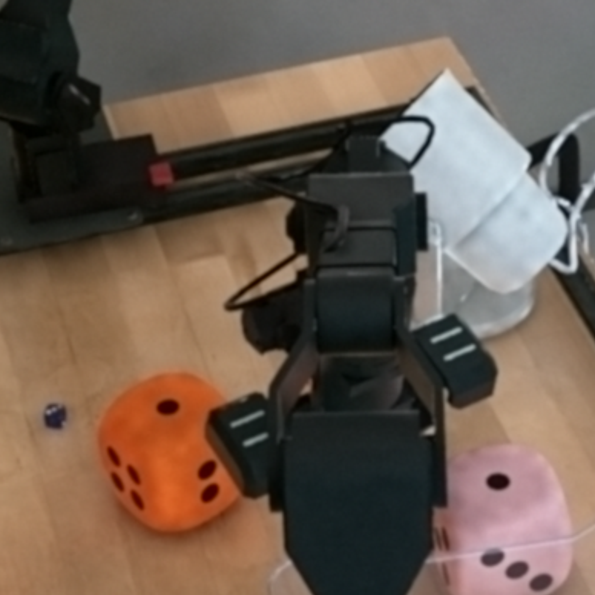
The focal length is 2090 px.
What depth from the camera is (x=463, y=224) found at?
1524 mm

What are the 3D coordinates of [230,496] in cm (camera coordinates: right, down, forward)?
(-4.6, 13.8, 145.8)

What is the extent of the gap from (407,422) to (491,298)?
2.165 ft

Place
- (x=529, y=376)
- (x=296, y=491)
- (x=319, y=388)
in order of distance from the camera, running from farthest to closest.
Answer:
(x=529, y=376) → (x=319, y=388) → (x=296, y=491)

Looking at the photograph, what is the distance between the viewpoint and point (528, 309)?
5.277 ft

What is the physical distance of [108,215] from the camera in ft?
5.596

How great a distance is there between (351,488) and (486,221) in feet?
2.001

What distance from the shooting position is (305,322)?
99.9 centimetres

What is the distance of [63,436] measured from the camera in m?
1.537

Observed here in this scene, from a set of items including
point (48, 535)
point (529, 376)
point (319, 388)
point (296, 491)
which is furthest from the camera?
point (529, 376)

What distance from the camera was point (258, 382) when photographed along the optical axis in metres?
1.571

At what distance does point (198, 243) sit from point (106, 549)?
347 mm

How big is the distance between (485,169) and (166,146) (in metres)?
0.392

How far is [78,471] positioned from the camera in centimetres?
150.7

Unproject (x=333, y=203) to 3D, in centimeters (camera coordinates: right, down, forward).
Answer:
(2.0, -5.2, 115.3)

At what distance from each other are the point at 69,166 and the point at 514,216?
37.4cm

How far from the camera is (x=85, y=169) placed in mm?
1713

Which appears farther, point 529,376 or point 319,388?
point 529,376

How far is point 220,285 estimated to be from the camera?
1663 millimetres

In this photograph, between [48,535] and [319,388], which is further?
[48,535]

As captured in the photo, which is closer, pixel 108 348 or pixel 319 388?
pixel 319 388

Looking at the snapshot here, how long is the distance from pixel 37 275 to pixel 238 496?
31.3 centimetres

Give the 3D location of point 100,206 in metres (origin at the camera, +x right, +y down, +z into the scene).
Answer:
(-0.161, -0.075, 1.706)
